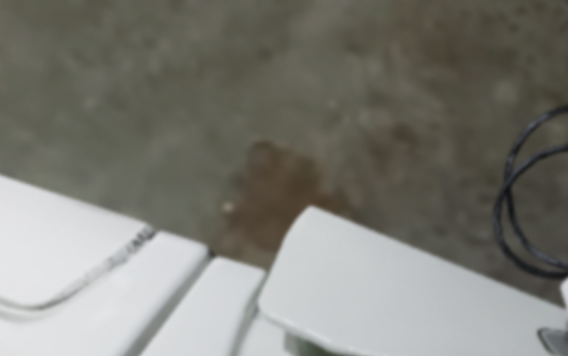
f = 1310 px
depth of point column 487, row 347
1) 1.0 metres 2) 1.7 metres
1) 1.0 metres
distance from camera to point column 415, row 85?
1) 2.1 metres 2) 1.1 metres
1) 2.1 metres
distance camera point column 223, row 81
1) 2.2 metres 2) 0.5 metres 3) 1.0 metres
1) 2.2 metres
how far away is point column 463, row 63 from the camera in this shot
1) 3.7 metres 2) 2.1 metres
2) 2.1 metres
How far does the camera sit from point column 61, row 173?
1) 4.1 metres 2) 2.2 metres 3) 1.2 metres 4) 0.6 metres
2) 2.2 metres
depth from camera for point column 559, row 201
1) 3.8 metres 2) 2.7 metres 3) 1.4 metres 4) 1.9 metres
4) 1.9 metres
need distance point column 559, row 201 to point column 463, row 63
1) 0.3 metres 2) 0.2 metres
1) 0.3 metres
